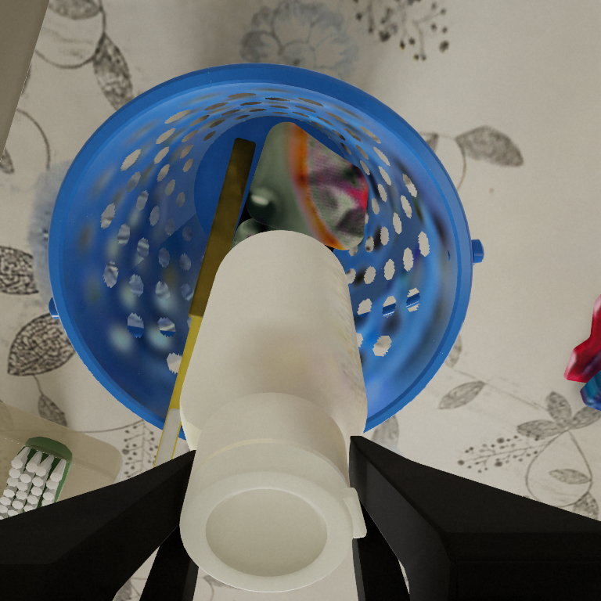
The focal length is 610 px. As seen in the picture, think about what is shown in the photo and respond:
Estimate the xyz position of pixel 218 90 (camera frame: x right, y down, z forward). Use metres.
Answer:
(-0.025, -0.063, 0.185)

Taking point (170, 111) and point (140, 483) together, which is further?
point (170, 111)

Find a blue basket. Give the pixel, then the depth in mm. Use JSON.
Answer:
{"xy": [80, 299], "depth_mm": 213}

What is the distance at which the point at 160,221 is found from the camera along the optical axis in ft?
0.87

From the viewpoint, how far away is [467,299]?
204mm

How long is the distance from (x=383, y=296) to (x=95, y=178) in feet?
0.40

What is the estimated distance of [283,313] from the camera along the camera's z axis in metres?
0.14

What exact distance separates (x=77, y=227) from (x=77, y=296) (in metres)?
0.03

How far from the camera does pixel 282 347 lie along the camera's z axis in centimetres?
12.8

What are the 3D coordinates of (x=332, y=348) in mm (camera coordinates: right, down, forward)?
(7, 10, 133)

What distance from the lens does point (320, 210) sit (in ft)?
0.86

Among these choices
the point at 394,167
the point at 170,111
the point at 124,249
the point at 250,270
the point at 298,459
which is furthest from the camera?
the point at 124,249

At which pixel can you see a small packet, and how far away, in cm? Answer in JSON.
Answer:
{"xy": [302, 204], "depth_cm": 26.2}

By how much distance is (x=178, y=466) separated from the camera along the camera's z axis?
0.11 metres

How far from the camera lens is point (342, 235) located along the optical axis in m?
0.27

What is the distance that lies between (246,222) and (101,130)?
0.10m

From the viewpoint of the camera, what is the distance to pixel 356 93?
17.6cm

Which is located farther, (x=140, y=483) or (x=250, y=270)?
(x=250, y=270)
